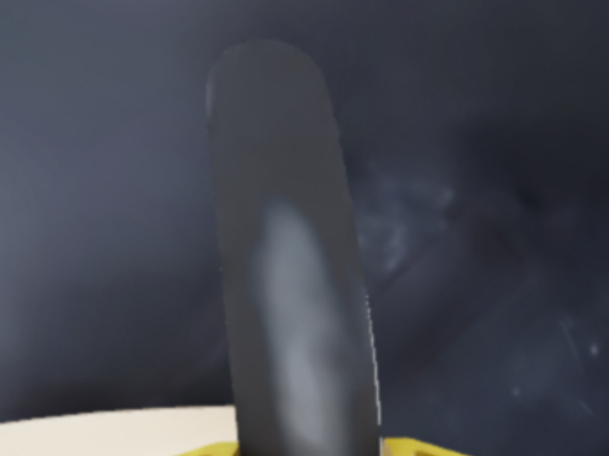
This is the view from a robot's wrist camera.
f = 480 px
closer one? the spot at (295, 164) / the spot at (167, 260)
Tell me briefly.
The spot at (295, 164) is closer.
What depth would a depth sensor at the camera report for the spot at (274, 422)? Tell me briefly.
Close to 3.3 inches.
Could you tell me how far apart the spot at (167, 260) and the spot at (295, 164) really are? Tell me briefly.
That's roughly 4.1 inches.
